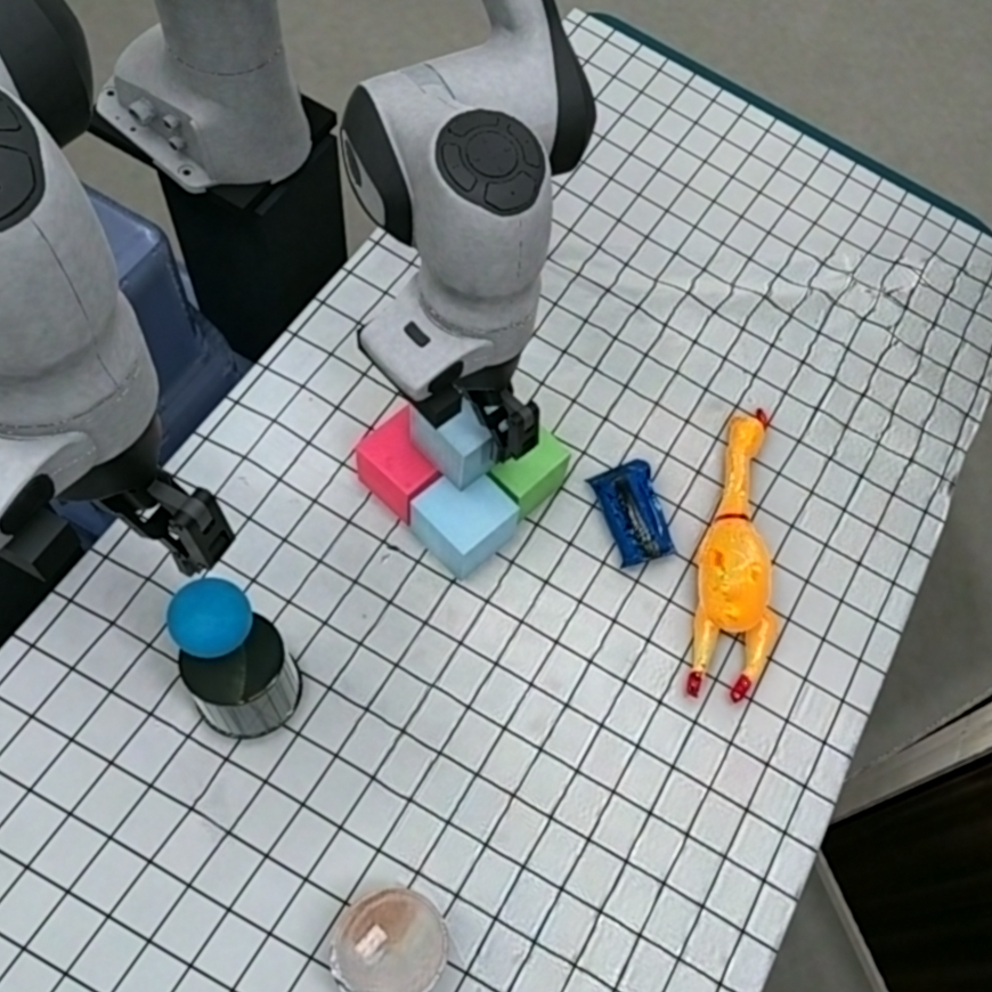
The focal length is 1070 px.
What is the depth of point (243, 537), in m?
1.000
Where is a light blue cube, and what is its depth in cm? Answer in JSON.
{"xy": [486, 523], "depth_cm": 97.8}
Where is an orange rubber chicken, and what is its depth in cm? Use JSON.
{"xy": [724, 568], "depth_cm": 101.4}
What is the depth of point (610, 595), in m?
1.048
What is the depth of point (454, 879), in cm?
91.4
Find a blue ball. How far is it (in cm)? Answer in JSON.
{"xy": [216, 631], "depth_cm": 81.1}
